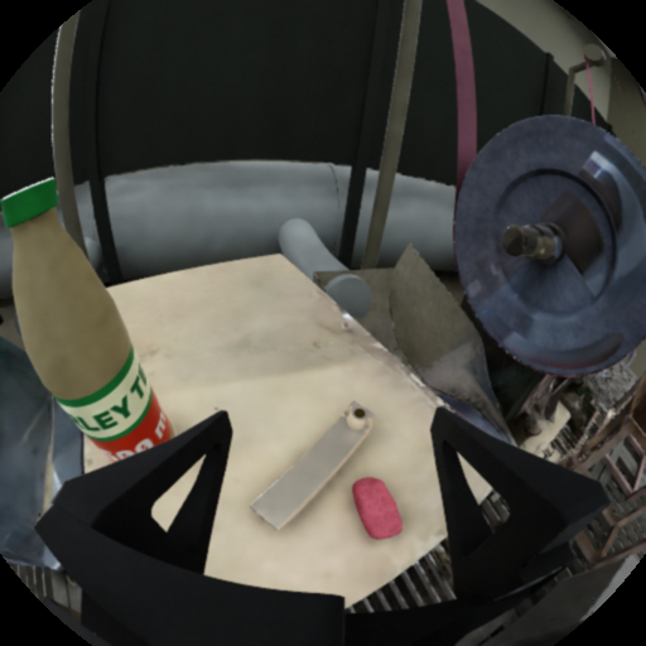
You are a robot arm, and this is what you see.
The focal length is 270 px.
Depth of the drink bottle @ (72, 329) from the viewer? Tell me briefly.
About 87 mm from the camera.
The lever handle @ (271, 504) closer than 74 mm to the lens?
No.
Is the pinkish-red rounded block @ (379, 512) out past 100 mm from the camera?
Yes.
